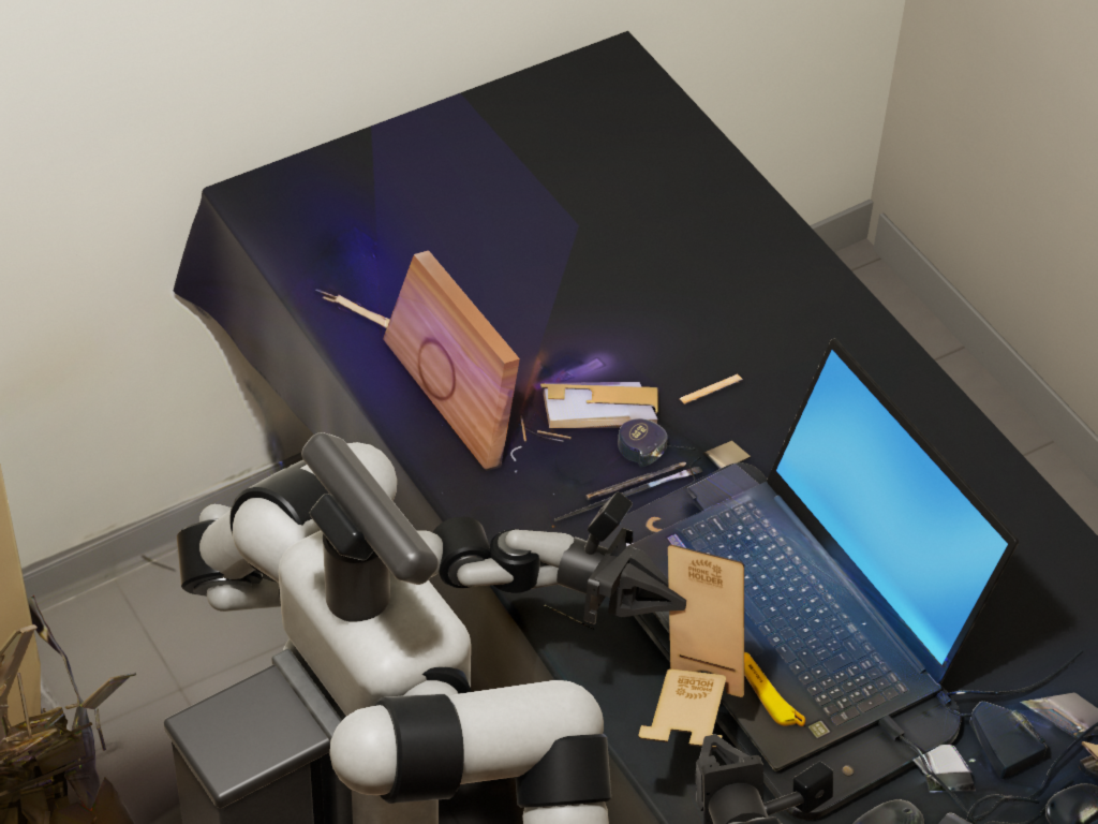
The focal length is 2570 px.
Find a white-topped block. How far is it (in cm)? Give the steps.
Location: (558, 413)
Opposite edges: (546, 408), (651, 408)
Size in the image = 651 − 546 = 105 px
True size ≈ 13.6 cm
Distance from the camera = focal length × true size / size in the image = 2570 × 13.6 / 105 = 332.9 cm
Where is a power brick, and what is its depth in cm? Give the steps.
Location: (1003, 752)
Opposite edges: (991, 703), (1025, 768)
Size in the image = √((1025 − 991)² + (768 − 703)²) = 73 px
True size ≈ 8.5 cm
Distance from the camera = focal length × true size / size in the image = 2570 × 8.5 / 73 = 299.2 cm
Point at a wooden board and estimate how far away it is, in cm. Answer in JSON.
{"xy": [438, 358], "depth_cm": 327.1}
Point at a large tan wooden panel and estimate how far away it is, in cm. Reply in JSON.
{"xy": [710, 577], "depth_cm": 283.0}
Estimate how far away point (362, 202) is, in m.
3.58
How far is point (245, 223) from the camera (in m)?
3.54
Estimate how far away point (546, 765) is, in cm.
235.4
